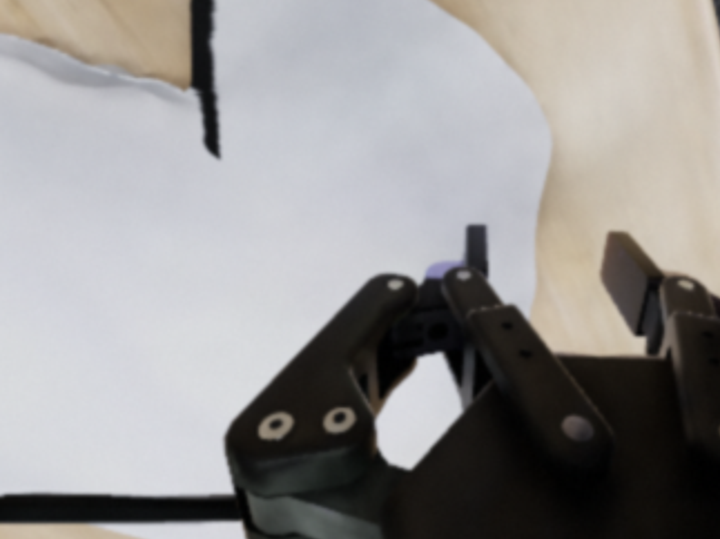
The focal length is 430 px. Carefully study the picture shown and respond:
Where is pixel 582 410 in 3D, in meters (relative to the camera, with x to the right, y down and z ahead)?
(0.038, 0.023, 0.065)

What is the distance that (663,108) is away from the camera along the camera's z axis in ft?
0.447

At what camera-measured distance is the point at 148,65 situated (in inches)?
7.36

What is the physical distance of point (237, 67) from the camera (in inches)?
6.77

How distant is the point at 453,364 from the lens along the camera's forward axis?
11.7 centimetres

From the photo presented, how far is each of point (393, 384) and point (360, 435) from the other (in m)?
0.043

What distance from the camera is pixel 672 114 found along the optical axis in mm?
136

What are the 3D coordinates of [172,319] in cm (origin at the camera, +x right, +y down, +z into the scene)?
(-7.8, 2.0, 24.2)

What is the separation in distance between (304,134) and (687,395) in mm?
158

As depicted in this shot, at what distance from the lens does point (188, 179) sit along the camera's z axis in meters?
0.203

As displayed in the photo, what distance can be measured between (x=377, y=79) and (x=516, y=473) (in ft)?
0.468

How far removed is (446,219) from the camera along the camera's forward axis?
17.9cm

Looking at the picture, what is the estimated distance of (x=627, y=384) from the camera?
0.076m

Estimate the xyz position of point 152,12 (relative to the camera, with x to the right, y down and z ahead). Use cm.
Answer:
(-6.9, -9.8, 17.6)

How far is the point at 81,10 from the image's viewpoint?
0.183m
